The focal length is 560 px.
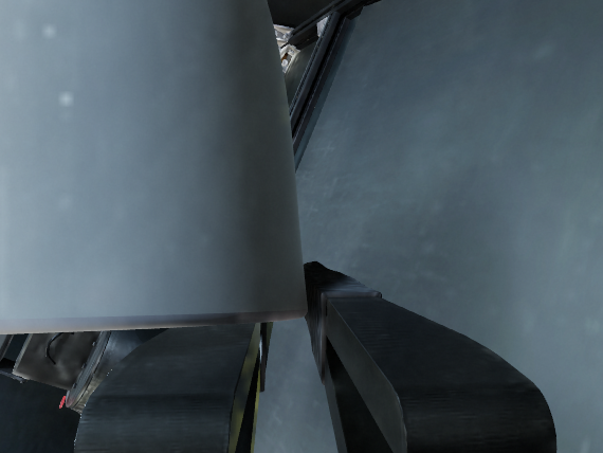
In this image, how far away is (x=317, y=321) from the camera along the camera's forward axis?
0.410 feet

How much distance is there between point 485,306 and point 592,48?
0.135 metres

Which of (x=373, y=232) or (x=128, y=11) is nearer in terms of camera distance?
(x=128, y=11)

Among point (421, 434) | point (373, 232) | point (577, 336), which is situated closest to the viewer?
point (421, 434)

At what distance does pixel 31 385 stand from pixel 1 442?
0.077 m

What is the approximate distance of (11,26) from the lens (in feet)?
0.258

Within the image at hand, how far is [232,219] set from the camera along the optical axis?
3.76 inches

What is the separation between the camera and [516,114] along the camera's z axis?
0.995 feet

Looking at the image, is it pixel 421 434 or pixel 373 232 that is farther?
pixel 373 232

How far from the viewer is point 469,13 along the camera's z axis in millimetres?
389

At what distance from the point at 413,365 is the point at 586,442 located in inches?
6.17

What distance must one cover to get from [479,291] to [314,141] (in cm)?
29.6

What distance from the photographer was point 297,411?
0.376 m

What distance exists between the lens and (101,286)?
0.078m

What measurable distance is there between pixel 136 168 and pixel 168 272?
0.016m

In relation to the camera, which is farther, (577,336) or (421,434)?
(577,336)

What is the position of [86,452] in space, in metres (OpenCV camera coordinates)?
(-0.026, 0.028, 0.068)

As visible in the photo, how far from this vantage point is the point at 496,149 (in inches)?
12.05

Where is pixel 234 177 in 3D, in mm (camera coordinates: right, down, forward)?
(-12, -9, 98)

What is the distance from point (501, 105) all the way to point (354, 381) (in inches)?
10.30

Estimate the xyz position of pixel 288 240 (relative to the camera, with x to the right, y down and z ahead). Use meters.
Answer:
(-0.003, 0.003, 0.113)

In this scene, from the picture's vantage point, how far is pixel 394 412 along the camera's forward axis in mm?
74

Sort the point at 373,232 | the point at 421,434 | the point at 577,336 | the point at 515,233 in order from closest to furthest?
the point at 421,434 → the point at 577,336 → the point at 515,233 → the point at 373,232
